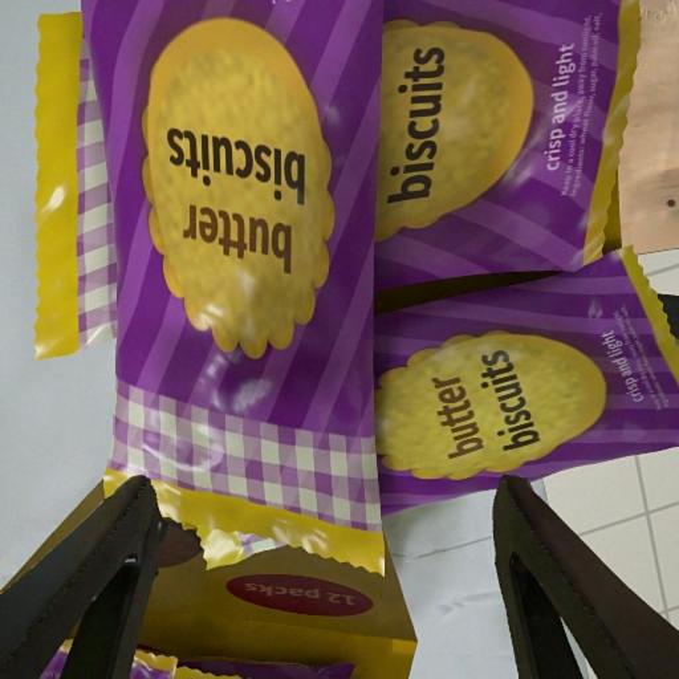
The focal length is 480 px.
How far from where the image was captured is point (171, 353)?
0.122 m

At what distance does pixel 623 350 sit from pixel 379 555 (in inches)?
4.08

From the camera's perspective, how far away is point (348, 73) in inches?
4.55

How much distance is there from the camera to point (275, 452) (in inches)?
5.08

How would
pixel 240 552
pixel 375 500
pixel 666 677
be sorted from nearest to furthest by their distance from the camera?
pixel 666 677 < pixel 375 500 < pixel 240 552

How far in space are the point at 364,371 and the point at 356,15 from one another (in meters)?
0.090

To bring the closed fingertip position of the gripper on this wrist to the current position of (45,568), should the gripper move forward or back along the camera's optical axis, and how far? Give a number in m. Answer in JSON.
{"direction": "back", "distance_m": 0.029}

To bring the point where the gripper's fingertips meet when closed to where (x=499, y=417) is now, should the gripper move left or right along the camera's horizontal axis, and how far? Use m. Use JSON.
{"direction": "right", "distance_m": 0.053}

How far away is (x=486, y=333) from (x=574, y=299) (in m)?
0.033

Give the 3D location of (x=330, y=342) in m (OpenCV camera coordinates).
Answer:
(-0.002, 0.001, 0.124)

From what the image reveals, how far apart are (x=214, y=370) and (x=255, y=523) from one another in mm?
53

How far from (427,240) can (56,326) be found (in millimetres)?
117

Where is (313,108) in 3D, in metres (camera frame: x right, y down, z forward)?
(-0.006, -0.055, 0.113)

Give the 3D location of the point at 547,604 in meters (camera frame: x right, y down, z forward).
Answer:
(0.038, 0.049, 0.088)

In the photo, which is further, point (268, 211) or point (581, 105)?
point (581, 105)

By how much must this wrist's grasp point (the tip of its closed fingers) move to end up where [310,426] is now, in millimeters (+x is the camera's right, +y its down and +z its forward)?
(-5, -9, 28)

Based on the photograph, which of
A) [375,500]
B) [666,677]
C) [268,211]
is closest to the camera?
[666,677]

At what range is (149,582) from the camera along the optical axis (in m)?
0.095

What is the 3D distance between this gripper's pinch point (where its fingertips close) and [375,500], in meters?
0.044

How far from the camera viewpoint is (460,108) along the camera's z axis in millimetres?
132

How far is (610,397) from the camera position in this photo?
0.513 ft

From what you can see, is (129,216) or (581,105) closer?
(129,216)

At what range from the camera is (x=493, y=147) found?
0.453 ft

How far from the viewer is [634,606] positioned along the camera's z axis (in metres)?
0.065

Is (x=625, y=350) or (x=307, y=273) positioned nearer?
(x=307, y=273)

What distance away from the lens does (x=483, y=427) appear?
14.9 centimetres

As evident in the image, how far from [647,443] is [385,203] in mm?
122
